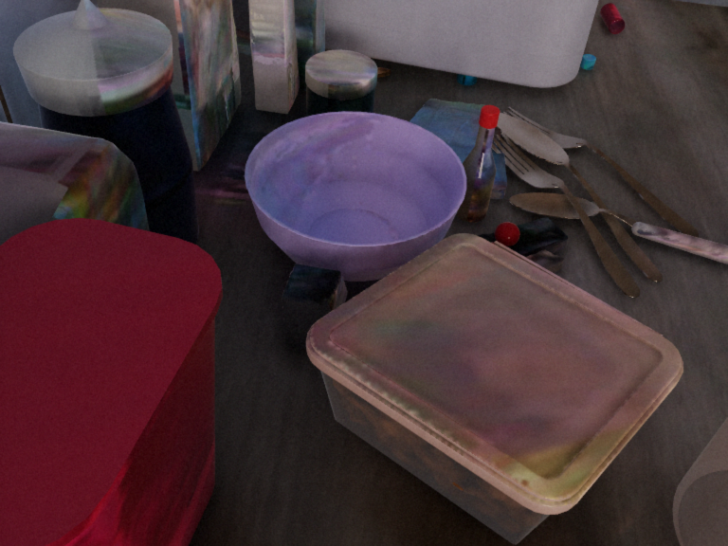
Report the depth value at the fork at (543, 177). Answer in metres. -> 0.585 m
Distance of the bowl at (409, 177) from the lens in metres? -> 0.539 m
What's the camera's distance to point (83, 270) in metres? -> 0.284 m
